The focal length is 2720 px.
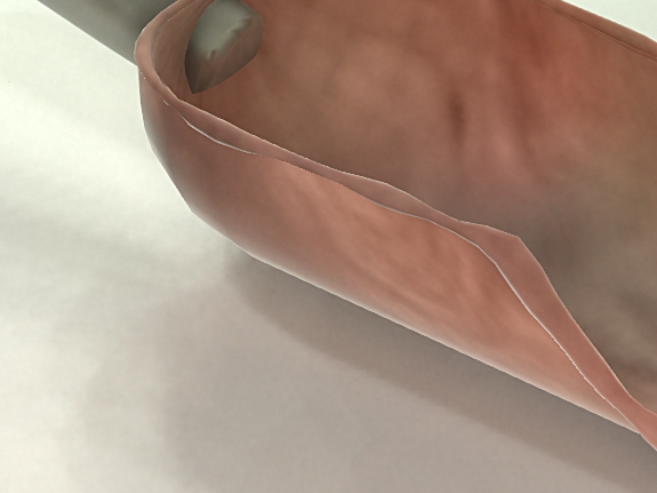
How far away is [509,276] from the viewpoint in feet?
1.39

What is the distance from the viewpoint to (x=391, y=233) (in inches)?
17.16

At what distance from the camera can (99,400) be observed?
0.45 m

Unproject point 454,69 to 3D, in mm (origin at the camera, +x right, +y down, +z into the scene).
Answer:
(23, -33, 508)

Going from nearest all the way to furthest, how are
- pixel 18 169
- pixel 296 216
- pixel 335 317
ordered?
pixel 296 216, pixel 335 317, pixel 18 169

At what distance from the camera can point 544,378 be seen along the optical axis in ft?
1.44

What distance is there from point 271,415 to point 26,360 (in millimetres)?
43

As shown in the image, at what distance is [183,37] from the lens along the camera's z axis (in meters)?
0.48

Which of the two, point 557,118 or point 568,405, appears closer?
point 568,405

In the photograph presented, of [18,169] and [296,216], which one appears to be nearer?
[296,216]

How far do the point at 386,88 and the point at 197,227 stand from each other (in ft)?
0.15

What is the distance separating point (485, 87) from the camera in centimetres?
50.5

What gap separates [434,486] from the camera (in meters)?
0.44

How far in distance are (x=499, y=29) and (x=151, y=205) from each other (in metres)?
0.07

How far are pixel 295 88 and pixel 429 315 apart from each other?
7.9 cm

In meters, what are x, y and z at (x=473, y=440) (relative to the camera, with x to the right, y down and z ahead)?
(0.024, 0.032, 0.453)

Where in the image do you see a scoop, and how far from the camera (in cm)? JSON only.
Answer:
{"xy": [634, 206], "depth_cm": 48.7}

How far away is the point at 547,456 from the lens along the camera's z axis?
45.1 cm
